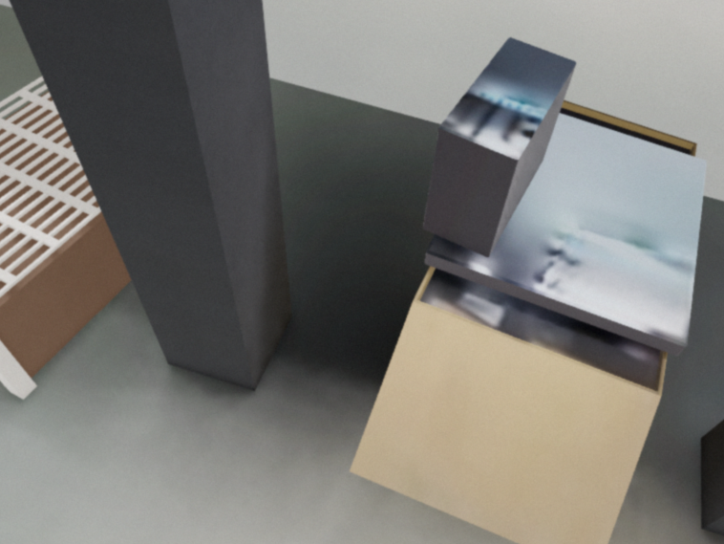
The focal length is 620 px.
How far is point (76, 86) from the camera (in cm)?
53.1
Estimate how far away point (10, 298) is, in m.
0.809
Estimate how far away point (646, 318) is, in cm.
72.1
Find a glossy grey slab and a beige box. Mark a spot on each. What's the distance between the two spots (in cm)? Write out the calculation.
Glossy grey slab: at (628, 215), depth ≈ 82.5 cm
Beige box: at (492, 424), depth ≈ 70.9 cm
Gap in the image plane ≈ 31.2 cm
Depth gap = 82.5 - 70.9 = 11.6 cm
Straight-line distance = sqrt(gap in the image plane^2 + depth gap^2) = sqrt(31.2^2 + 11.6^2) = 33.3 cm
